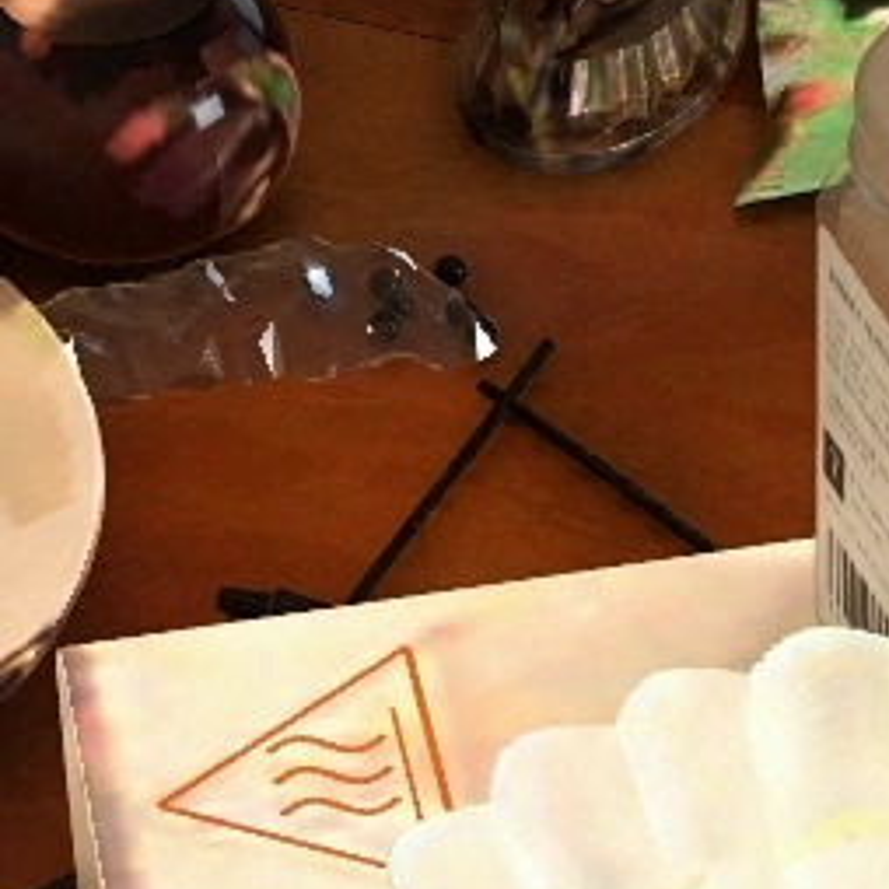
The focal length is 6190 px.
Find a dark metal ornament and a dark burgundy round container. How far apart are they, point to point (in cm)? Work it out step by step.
Dark metal ornament: at (603, 68), depth: about 127.3 cm
Dark burgundy round container: at (190, 127), depth: about 121.9 cm
Difference across the image: about 7.9 cm
Depth difference = 127.3 - 121.9 = 5.4 cm
Distance = sqrt(difference across the image^2 + depth difference^2) = sqrt(7.9^2 + 5.4^2) = 9.6 cm
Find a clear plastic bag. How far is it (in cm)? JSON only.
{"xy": [267, 292], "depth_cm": 122.4}
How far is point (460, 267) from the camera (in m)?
1.246
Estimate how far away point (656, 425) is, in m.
1.222
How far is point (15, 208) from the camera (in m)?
1.229
